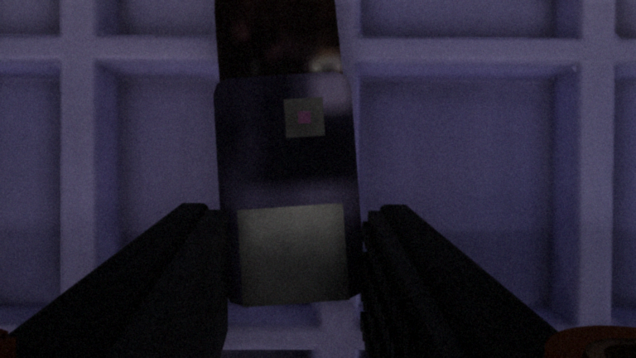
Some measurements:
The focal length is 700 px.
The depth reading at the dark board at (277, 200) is eleven centimetres.
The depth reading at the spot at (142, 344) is five centimetres.
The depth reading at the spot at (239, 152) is eleven centimetres.
